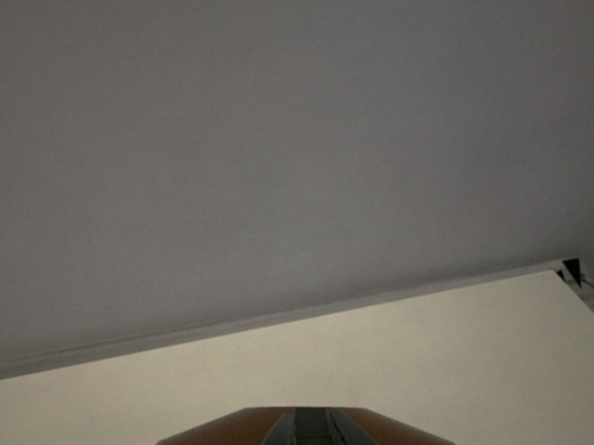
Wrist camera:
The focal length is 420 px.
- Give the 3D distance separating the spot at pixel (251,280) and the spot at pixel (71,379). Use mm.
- They're about 240 millimetres apart.
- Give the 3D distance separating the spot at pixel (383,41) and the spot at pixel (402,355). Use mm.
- They're about 361 millimetres apart.
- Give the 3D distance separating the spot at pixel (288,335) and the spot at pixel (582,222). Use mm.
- They're about 449 millimetres apart.
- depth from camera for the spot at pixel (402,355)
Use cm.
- 52.0 centimetres or so.
